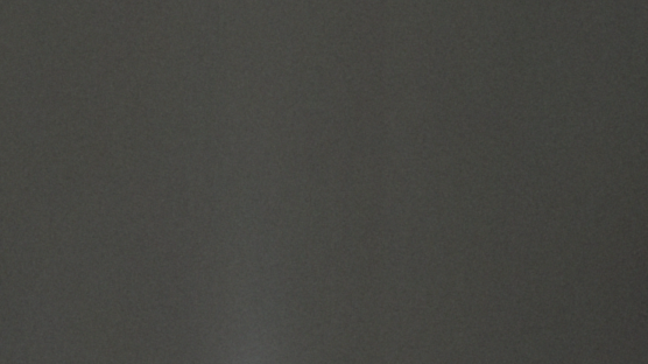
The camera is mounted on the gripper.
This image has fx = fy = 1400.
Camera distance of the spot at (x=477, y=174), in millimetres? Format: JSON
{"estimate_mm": 51}

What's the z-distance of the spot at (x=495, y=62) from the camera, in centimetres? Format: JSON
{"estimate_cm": 4.7}

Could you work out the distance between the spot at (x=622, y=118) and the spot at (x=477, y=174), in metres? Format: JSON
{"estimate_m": 0.006}

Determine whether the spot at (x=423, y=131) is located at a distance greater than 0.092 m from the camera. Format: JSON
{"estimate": false}

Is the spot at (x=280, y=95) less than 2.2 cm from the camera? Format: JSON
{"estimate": false}

